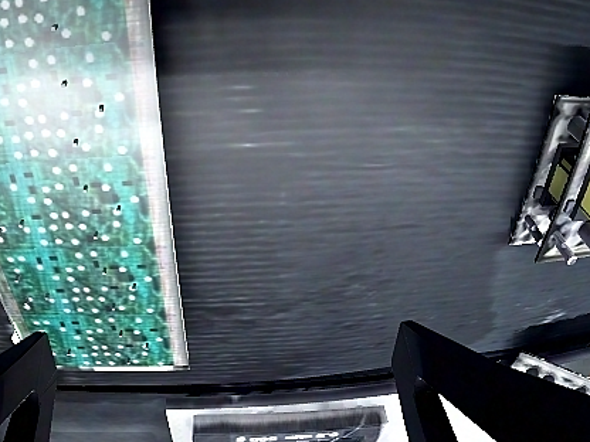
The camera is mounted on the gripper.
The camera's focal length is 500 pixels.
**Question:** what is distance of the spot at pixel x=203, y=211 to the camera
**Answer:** 17.2 cm.

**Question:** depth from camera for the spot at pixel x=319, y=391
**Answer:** 25.4 cm.

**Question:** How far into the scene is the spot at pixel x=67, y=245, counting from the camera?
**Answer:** 15.0 cm.

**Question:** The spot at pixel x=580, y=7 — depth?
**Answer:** 14.4 cm.

